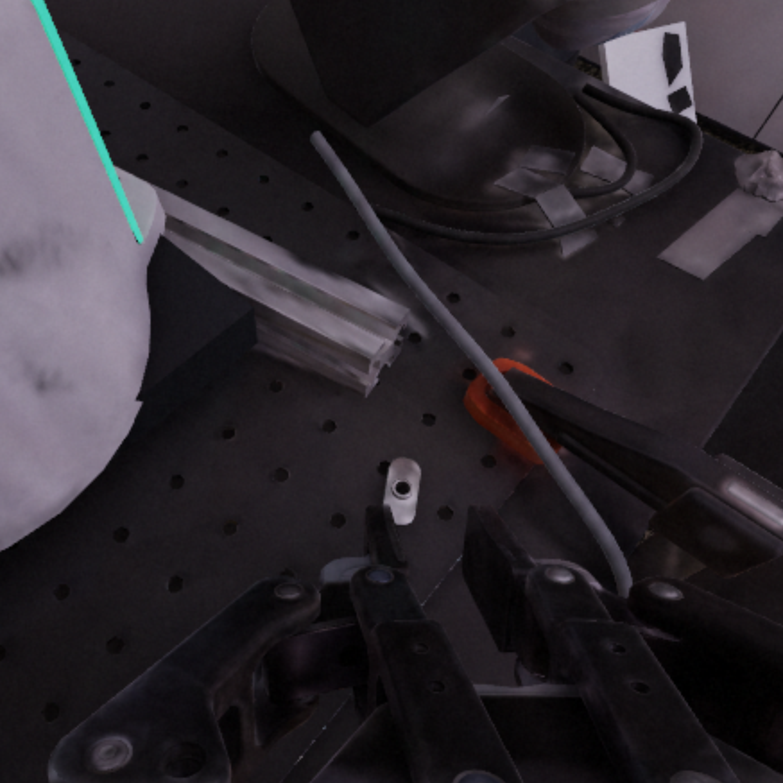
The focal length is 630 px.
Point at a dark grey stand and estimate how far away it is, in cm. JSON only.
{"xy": [375, 51], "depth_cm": 26.1}
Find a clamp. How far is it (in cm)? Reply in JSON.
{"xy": [731, 527], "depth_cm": 17.4}
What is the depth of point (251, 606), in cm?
11.6
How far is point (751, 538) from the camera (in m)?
0.17
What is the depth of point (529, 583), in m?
0.13
